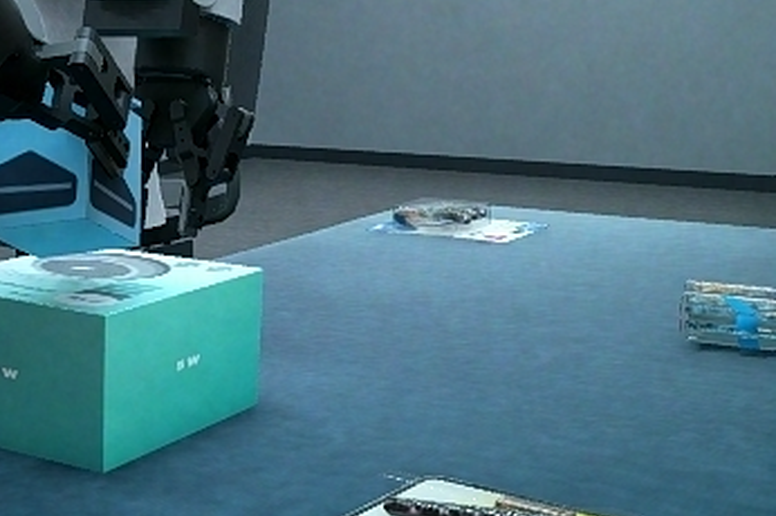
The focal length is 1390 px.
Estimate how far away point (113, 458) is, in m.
0.807
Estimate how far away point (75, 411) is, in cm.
80.8
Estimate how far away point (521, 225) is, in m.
1.571
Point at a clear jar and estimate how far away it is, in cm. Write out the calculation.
Position in the image: (698, 317)
Edges: (726, 345), (731, 282)
Size in pixels = √((731 − 726)² + (345 − 282)²) = 63 px
Physical size ≈ 4.7 cm
Distance = focal length × physical size / size in pixels = 1390 × 4.7 / 63 = 103.7 cm
